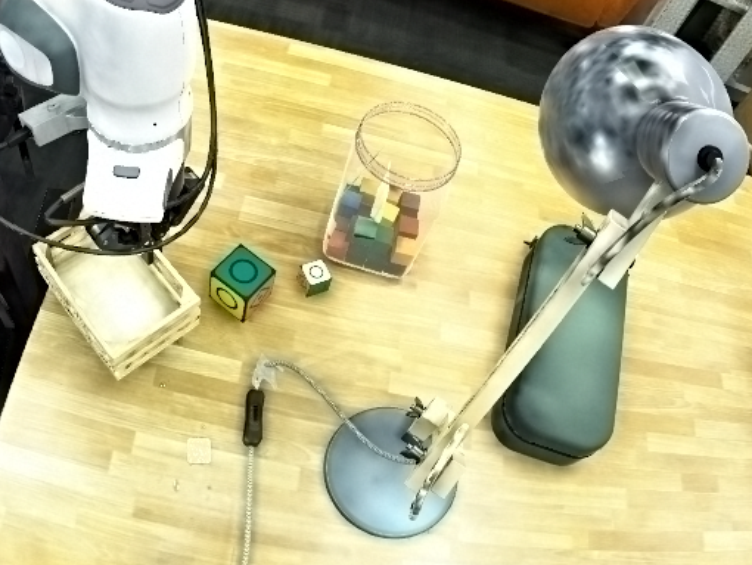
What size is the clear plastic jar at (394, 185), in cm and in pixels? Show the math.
True size ≈ 21.2 cm
Edges: (367, 271), (420, 106)
Size in the image = √((420 - 367)² + (271 - 106)²) = 173 px
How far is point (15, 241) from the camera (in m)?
1.079
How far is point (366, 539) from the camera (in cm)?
62.9
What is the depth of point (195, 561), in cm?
56.9
